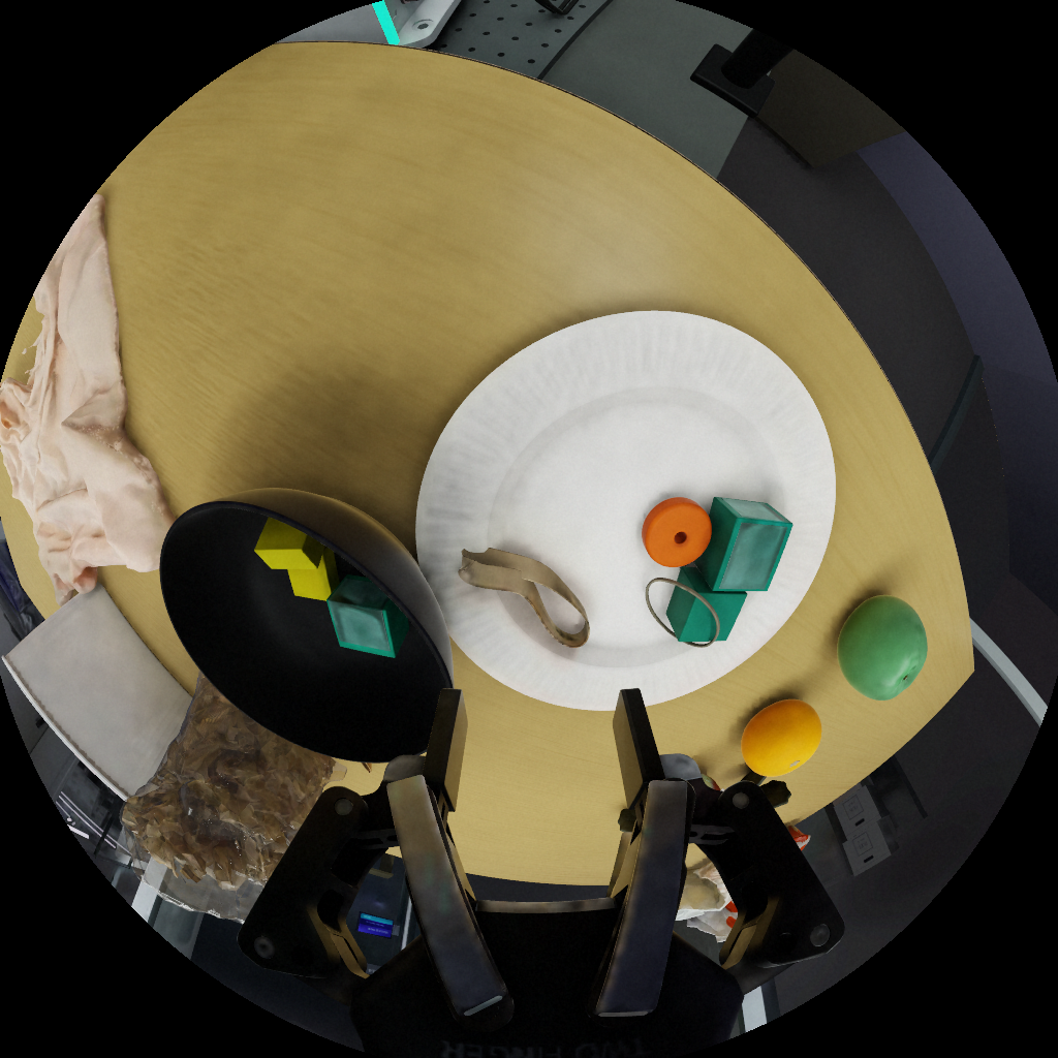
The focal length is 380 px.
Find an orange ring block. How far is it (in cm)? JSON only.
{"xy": [665, 536], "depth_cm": 17.5}
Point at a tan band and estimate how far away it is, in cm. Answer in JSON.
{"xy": [485, 565], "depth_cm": 17.6}
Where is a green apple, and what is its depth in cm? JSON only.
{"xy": [892, 648], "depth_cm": 16.6}
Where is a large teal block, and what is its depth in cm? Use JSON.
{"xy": [753, 560], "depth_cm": 16.3}
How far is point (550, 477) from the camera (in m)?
0.175
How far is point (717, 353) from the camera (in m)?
0.133
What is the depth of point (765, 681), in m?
0.249
